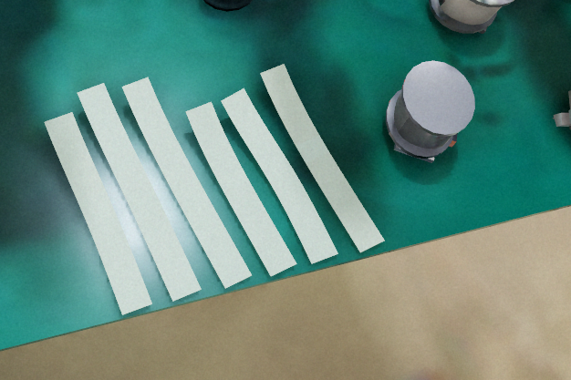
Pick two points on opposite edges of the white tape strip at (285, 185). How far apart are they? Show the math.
Real size ≈ 7.9 cm
Opposite edges: (234, 93), (326, 258)
Size in the image = sqrt((326 - 234)^2 + (258 - 93)^2) = 189 px
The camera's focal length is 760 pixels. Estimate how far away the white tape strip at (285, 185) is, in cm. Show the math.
Depth = focal length * real size / size in the image = 760 * 7.9 / 189 = 31.8 cm
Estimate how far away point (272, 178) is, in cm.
31.8
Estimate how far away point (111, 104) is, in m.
0.319
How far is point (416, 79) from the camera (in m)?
0.317
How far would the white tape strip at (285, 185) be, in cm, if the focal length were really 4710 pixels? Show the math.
Depth = focal length * real size / size in the image = 4710 * 7.9 / 189 = 196.9 cm
